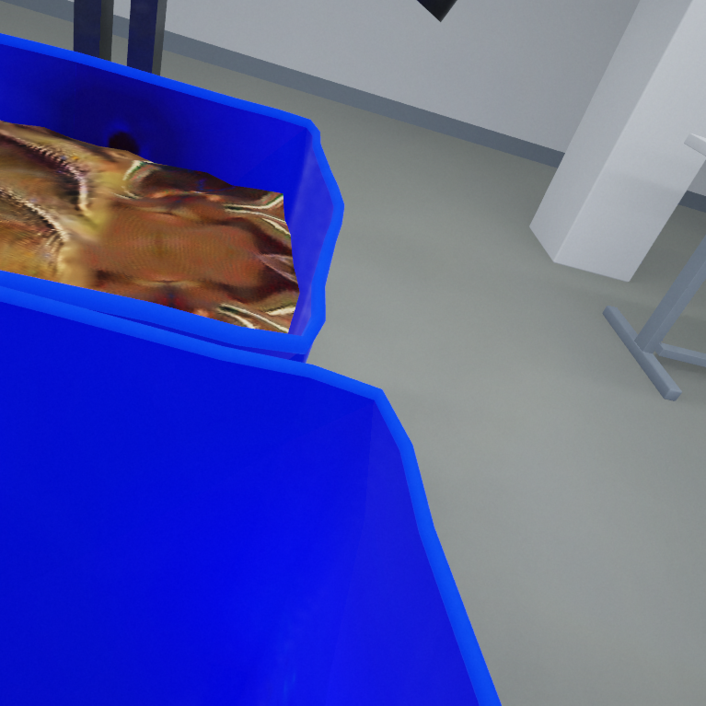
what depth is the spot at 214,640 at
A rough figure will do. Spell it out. fifty-one centimetres
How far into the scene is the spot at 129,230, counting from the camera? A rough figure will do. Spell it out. sixty-six centimetres
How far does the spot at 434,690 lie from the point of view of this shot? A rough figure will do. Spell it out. twenty-six centimetres
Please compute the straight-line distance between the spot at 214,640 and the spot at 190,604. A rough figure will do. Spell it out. five centimetres
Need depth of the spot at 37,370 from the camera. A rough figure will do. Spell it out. thirty-six centimetres
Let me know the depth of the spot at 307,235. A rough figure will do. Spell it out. seventy centimetres
